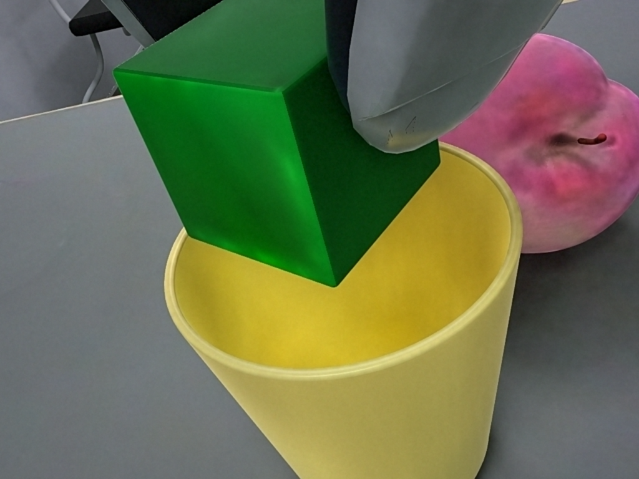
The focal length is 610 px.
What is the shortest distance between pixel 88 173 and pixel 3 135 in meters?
0.120

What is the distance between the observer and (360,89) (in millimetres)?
76

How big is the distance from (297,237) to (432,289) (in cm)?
8.5

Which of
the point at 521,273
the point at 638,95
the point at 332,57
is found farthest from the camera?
the point at 638,95

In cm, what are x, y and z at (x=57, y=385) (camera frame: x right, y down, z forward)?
(-10.1, 5.6, 23.4)

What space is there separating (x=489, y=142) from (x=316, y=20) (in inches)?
3.99

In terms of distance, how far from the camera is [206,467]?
19.2 cm

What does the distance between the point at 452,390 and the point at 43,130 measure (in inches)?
15.38

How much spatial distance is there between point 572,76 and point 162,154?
0.136 meters

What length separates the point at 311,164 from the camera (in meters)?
0.091

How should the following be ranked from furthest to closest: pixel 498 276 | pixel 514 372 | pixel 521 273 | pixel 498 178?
pixel 521 273
pixel 514 372
pixel 498 178
pixel 498 276

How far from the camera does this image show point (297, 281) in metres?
0.179

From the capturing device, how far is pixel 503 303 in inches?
4.53

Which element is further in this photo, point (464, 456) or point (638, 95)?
point (638, 95)

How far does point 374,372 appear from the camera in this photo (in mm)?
103

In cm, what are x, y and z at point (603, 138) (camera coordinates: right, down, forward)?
(8.4, -3.0, 18.1)

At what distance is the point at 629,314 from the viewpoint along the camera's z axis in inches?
7.90

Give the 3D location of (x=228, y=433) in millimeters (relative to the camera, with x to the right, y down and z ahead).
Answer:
(-30, 64, 200)

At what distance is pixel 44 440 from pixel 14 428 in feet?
0.054

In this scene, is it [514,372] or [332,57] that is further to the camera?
[514,372]

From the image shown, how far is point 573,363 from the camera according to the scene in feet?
0.628

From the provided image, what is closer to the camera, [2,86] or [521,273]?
[521,273]

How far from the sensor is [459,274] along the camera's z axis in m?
0.164
